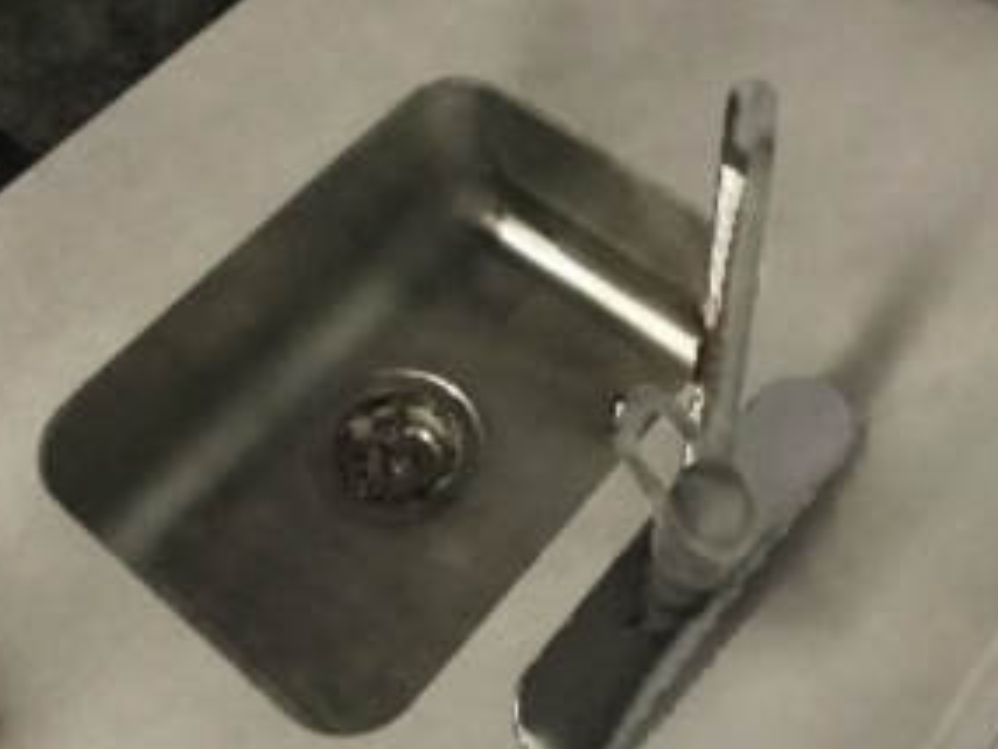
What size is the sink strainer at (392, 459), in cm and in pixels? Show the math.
True size ≈ 7.8 cm
Edges: (359, 493), (439, 413)
Size in the image = √((439 - 359)² + (493 - 413)²) = 113 px
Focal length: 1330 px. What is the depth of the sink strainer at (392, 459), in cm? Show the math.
Depth = focal length × true size / size in the image = 1330 × 7.8 / 113 = 91.8 cm
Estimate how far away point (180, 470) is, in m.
0.892
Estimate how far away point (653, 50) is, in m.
0.884
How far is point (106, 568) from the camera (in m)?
0.703
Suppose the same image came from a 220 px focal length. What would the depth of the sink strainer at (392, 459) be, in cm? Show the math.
Depth = focal length × true size / size in the image = 220 × 7.8 / 113 = 15.2 cm
